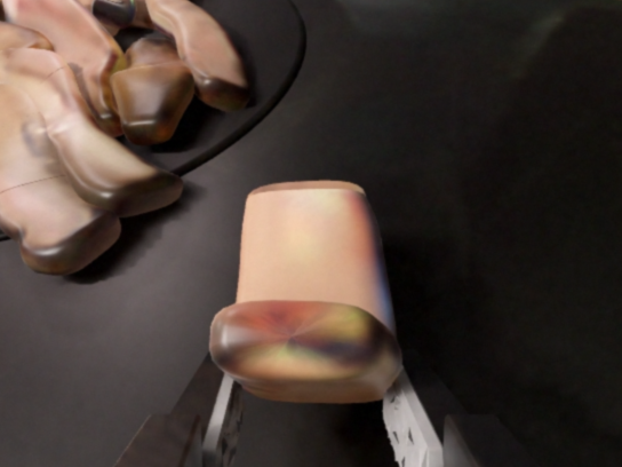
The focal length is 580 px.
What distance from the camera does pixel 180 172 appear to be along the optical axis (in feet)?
0.752

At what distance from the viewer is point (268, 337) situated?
87mm

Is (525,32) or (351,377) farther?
(525,32)

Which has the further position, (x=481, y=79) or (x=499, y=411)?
(x=481, y=79)

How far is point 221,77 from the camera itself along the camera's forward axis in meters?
0.249

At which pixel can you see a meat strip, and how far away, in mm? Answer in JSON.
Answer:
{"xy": [293, 243], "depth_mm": 143}

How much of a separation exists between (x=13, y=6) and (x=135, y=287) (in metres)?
0.191

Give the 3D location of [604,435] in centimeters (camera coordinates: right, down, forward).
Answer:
(7.5, 5.2, 15.1)

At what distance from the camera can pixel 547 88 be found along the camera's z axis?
27.3 centimetres

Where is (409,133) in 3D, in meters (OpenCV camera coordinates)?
(0.042, -0.042, 0.249)

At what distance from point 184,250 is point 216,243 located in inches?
0.44

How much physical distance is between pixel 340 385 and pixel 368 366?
0.039 ft

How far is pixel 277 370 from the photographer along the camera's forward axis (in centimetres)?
8.7

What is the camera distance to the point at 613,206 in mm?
214

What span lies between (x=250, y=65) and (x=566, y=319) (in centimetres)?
18.8

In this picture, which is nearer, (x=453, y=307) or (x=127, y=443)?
(x=127, y=443)

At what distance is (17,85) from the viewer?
0.244 m

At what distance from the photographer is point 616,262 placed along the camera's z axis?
0.637 ft
